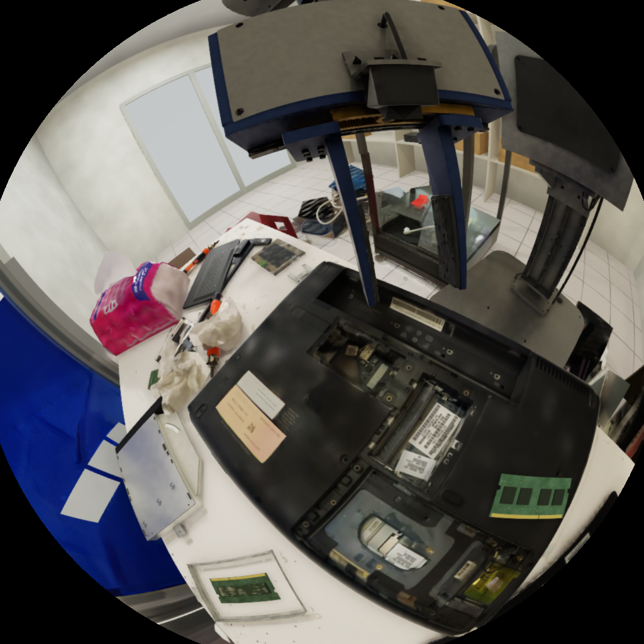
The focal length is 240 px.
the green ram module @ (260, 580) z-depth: 10.5 centimeters.
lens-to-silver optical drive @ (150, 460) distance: 17.9 centimeters.
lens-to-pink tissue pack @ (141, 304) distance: 27.8 centimeters.
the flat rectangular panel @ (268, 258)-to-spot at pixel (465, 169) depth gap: 25.7 centimeters.
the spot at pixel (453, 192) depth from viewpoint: 9.3 centimeters.
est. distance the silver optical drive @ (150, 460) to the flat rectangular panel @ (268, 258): 31.8 centimeters.
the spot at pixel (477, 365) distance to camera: 16.1 centimeters.
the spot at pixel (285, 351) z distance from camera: 19.6 centimeters.
